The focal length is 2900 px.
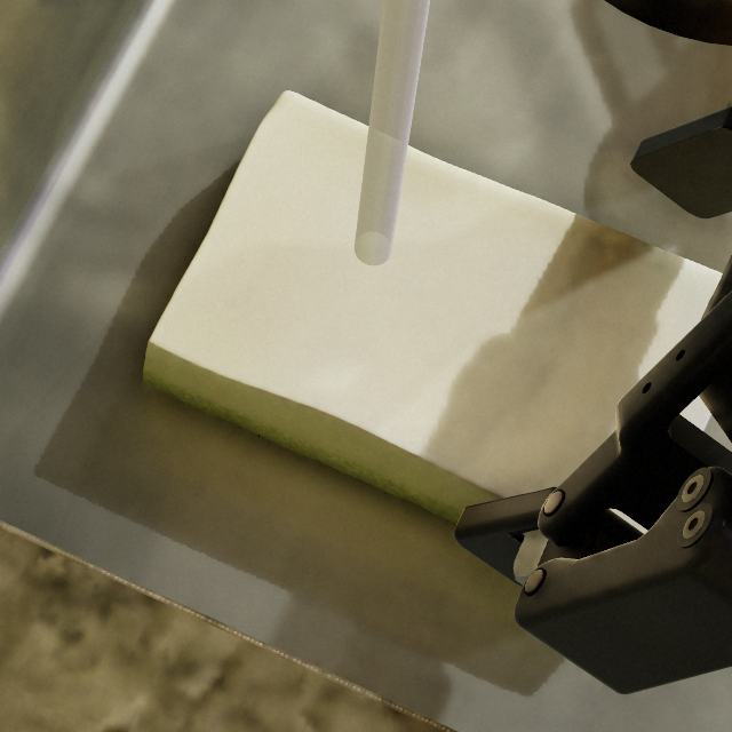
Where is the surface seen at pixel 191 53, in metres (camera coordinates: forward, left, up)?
(0.654, 0.039, 0.070)

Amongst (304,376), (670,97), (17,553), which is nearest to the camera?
(17,553)

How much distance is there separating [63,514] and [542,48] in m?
0.155

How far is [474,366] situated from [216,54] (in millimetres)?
102

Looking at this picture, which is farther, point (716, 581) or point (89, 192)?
point (89, 192)

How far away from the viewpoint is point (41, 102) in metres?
0.608

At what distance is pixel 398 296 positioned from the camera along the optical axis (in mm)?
613

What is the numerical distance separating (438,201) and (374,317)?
3.0 centimetres

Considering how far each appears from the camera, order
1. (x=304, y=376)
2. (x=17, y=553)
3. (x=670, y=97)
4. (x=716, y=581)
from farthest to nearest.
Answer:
(x=670, y=97) → (x=304, y=376) → (x=716, y=581) → (x=17, y=553)

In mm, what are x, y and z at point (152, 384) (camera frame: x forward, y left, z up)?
(622, 46, -4)

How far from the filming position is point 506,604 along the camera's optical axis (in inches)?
23.99

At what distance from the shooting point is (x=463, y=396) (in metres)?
0.604

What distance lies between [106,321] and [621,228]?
4.57 inches

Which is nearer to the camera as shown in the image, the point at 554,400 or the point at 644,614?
the point at 644,614

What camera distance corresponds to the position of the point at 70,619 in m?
0.443

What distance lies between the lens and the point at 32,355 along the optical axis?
62.5 centimetres

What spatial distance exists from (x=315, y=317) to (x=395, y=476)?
0.037 metres

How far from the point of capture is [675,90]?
0.660 meters

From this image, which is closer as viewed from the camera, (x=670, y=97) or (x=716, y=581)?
(x=716, y=581)

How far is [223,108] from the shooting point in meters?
0.650

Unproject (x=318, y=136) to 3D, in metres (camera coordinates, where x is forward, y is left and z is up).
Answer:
(0.625, 0.010, 0.049)

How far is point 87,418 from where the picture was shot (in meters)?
0.620

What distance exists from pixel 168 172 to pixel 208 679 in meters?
0.223
